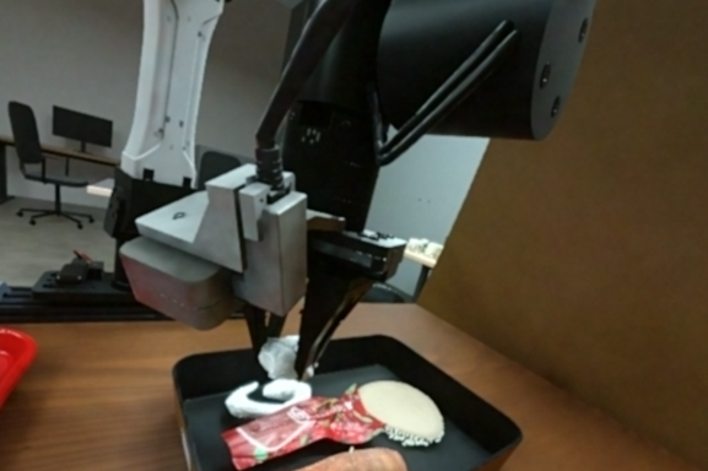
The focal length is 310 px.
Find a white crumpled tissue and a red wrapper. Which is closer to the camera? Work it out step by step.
White crumpled tissue: at (282, 366), depth ≈ 18.9 cm
Red wrapper: at (349, 411), depth ≈ 27.9 cm
Comparison: 18.9 < 27.9
Closer to the camera: white crumpled tissue
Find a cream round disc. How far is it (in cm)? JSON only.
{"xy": [426, 420], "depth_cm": 31.1}
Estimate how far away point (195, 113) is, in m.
0.331
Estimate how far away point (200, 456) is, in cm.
22.5
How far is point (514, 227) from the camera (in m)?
0.556
